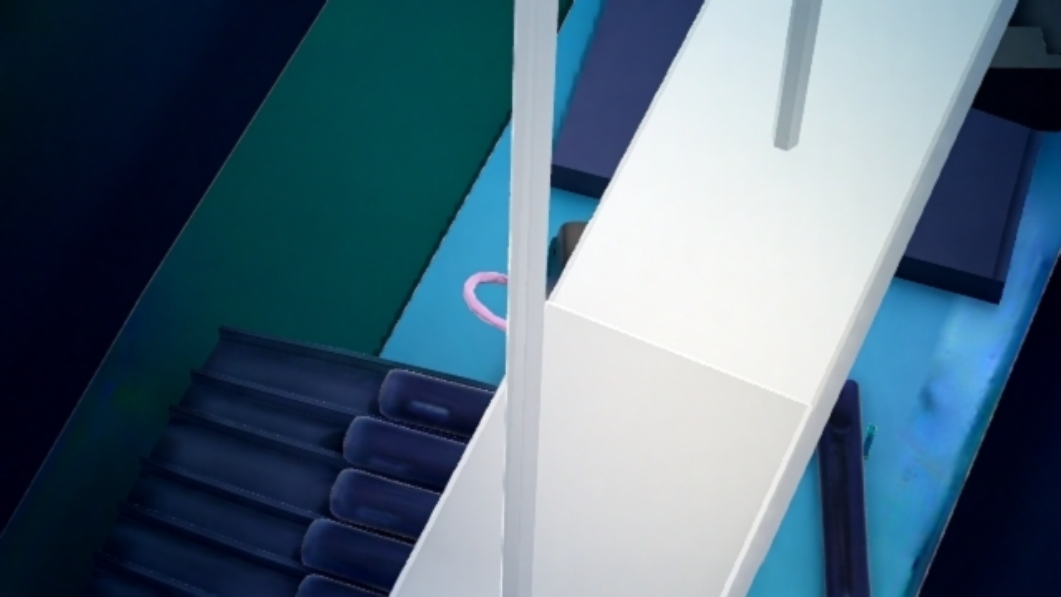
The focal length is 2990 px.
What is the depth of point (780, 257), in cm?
83.0
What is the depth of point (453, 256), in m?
2.20
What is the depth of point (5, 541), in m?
2.15
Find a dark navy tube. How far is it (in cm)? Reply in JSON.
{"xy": [375, 549], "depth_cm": 181.2}
